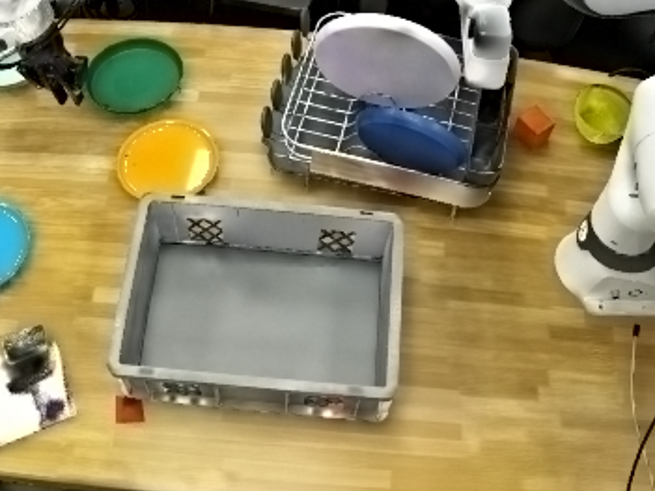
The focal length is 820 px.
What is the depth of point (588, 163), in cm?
145.2
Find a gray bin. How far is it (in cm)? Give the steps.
Location: (265, 305)
Opposite edges: (119, 293), (401, 318)
Span in pixels = √((401 − 119)² + (318 − 293)²) = 283 px
True span ≈ 39.9 cm
Distance from the camera = focal length × true span / span in pixels = 820 × 39.9 / 283 = 115.6 cm
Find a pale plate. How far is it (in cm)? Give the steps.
Location: (409, 79)
Opposite edges: (315, 37), (457, 84)
Span in pixels = √((457 − 315)² + (84 − 37)²) = 150 px
True span ≈ 23.9 cm
Distance from the camera = focal length × true span / span in pixels = 820 × 23.9 / 150 = 130.7 cm
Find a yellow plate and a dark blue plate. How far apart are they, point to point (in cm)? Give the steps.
Yellow plate: pixel (163, 168), depth ≈ 131.9 cm
Dark blue plate: pixel (417, 150), depth ≈ 123.4 cm
Difference across the image ≈ 42.7 cm
Depth difference = 131.9 − 123.4 = 8.5 cm
Straight-line distance = √(difference across the image² + depth difference²) = √(42.7² + 8.5²) = 43.5 cm
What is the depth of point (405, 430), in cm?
120.8
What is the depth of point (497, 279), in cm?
132.8
